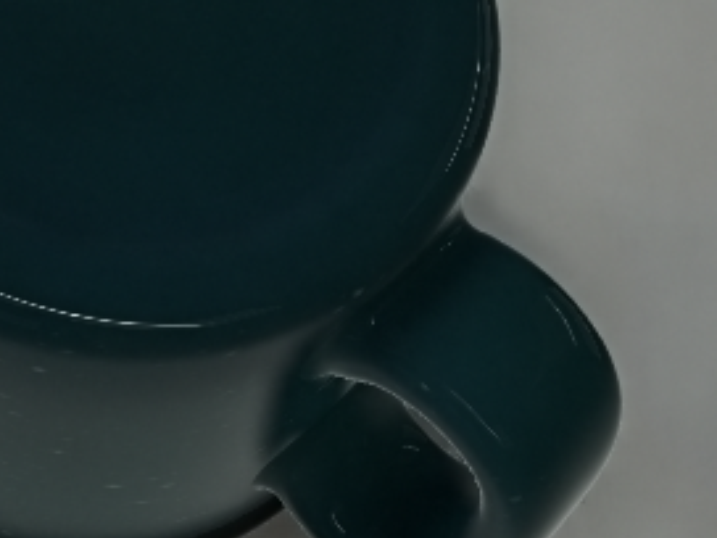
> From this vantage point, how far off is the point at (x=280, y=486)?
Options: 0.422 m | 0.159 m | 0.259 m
0.259 m
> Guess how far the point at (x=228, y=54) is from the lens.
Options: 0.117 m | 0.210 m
0.210 m
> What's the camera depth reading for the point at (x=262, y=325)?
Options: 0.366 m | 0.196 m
0.196 m
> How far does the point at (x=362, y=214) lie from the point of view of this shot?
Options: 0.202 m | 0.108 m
0.202 m
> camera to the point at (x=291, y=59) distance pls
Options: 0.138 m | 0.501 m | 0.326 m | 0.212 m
0.212 m
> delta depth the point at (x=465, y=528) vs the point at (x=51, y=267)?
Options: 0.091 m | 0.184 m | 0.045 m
0.045 m
